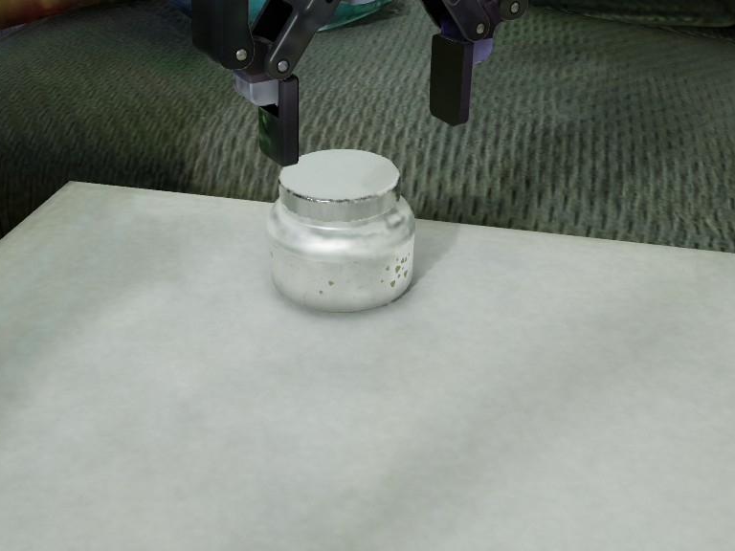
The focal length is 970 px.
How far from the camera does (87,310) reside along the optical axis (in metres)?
0.51

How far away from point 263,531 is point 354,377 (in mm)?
104

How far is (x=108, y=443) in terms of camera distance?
419 mm

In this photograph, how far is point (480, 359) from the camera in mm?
471

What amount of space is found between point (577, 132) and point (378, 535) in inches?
20.50

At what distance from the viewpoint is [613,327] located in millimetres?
493

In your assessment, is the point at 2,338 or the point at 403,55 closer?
the point at 2,338

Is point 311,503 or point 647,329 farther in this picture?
point 647,329

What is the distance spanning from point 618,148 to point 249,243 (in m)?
0.37

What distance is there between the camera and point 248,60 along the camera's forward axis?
0.36 m

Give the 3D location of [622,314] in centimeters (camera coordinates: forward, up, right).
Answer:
(50.3, -2.0, 13.2)

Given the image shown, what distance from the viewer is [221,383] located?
1.494 ft

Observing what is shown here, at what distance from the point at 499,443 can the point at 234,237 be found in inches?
9.01

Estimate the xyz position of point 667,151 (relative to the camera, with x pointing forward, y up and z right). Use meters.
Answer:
(0.811, 0.103, 0.249)

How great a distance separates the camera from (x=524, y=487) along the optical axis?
395 mm

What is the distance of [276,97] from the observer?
37.7cm

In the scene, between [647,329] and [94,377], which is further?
[647,329]
